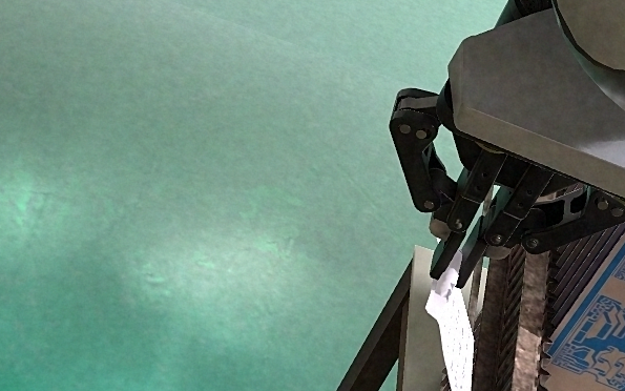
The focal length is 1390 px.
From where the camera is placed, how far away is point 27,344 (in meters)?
2.047

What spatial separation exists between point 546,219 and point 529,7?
164 mm

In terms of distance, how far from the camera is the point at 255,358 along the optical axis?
2.174 m

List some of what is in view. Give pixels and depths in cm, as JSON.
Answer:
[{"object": "paper sheet", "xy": [454, 324], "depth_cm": 77.2}]

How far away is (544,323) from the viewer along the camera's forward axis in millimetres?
874

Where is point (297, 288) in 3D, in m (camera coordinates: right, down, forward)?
(-0.023, 0.153, 2.313)

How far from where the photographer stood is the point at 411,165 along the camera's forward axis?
0.680m

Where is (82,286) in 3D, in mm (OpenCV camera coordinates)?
(-350, 138, 2159)

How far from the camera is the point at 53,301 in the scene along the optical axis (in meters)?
2.119

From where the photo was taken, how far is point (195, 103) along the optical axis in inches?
100.72

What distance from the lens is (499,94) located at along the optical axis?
0.551m

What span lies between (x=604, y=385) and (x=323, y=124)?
1792 millimetres

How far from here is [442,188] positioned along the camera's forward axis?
0.697 meters
